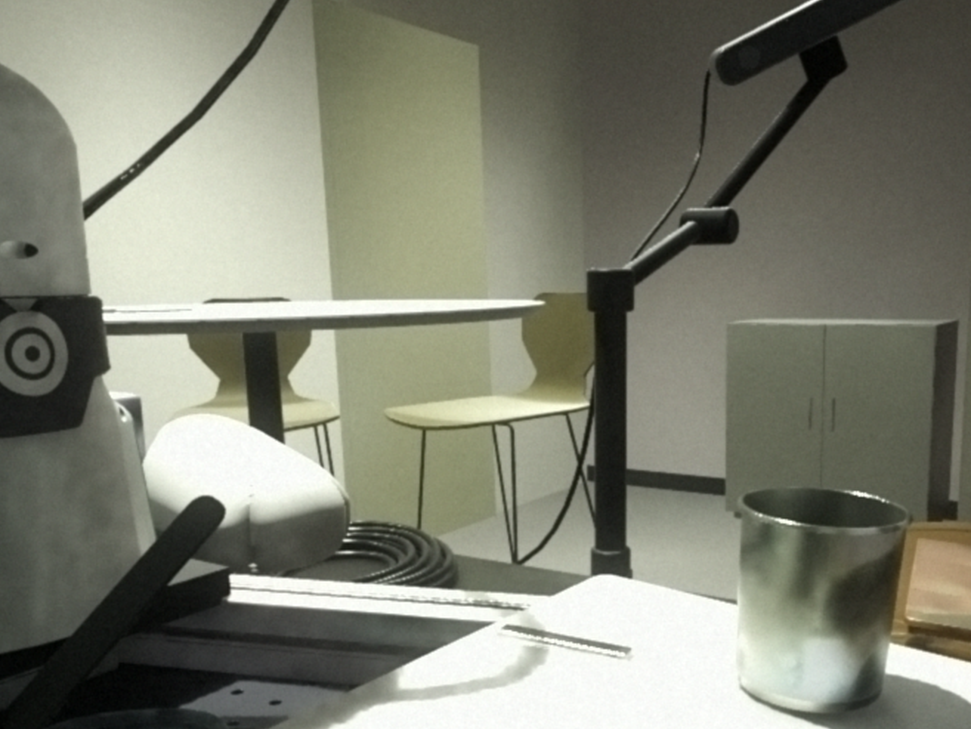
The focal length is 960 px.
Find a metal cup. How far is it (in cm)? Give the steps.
Location: (798, 589)
Edges: (737, 598), (895, 601)
Apparent span = √((895 - 737)² + (601 - 598)²) = 158 px
Physical span ≈ 5.6 cm
Distance = focal length × physical span / apparent span = 960 × 5.6 / 158 = 34.0 cm
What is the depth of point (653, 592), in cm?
46.7
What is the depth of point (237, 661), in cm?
48.1
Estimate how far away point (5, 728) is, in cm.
25.1
